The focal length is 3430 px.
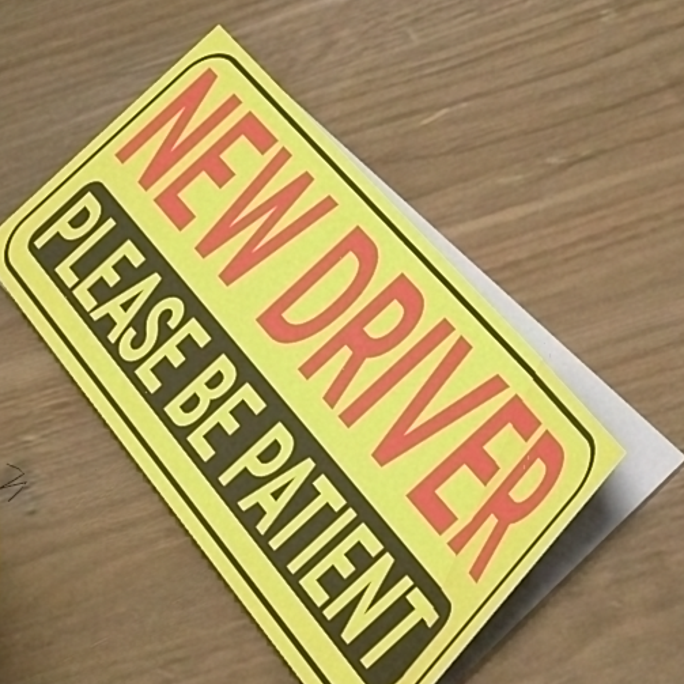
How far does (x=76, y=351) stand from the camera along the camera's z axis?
986 millimetres

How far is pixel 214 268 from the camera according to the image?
0.974 meters

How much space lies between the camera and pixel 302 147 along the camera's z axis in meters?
0.983

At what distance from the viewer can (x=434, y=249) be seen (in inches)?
36.54

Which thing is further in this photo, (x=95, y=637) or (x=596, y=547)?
(x=95, y=637)

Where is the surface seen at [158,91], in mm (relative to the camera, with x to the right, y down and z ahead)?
(-55, -75, 1035)

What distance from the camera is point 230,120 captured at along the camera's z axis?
3.307 ft

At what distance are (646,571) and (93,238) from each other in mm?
251

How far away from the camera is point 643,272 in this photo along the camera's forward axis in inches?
34.86

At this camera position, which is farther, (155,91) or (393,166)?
(155,91)

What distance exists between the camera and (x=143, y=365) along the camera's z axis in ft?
3.171

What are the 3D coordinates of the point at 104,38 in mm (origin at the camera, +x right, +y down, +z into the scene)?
(-74, -95, 1072)

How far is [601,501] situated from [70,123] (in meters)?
0.278

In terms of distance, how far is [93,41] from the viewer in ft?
3.525

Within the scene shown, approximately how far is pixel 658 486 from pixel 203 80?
0.813 ft

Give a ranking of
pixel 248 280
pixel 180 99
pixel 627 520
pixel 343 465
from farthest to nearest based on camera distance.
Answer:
pixel 180 99, pixel 248 280, pixel 343 465, pixel 627 520

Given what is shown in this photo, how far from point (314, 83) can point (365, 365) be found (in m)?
0.119
